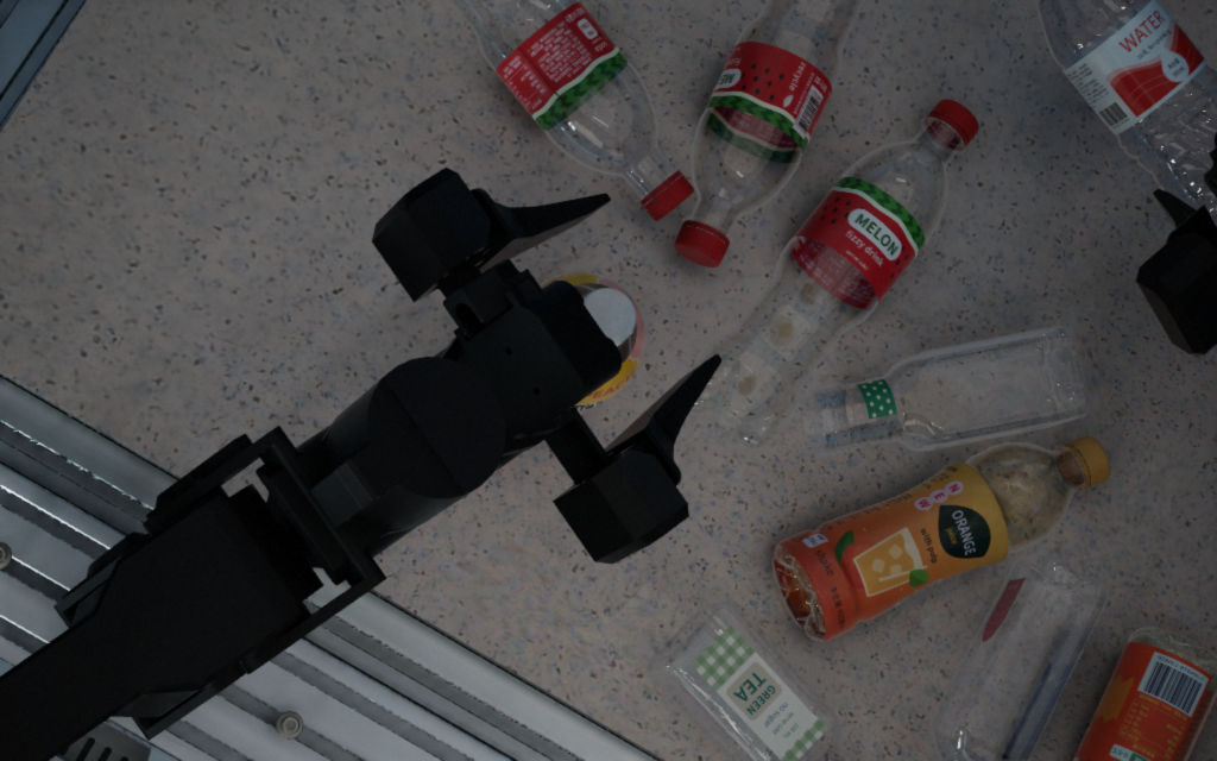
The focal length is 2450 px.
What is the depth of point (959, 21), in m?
1.49
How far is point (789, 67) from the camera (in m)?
1.40
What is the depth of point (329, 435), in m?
0.99
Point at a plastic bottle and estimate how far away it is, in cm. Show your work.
Location: (838, 585)
Endpoints: (783, 600), (1084, 462)
Size in the image = √((1084 - 783)² + (600 - 462)²) = 331 px
Actual size ≈ 19.3 cm
Distance = focal length · actual size / size in the image = 2450 · 19.3 / 331 = 142.9 cm
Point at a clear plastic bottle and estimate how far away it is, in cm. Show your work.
Location: (1006, 689)
Endpoints: (971, 644), (1063, 690)
Size in the image = √((1063 - 971)² + (690 - 644)²) = 103 px
Actual size ≈ 6.1 cm
Distance = focal length · actual size / size in the image = 2450 · 6.1 / 103 = 145.1 cm
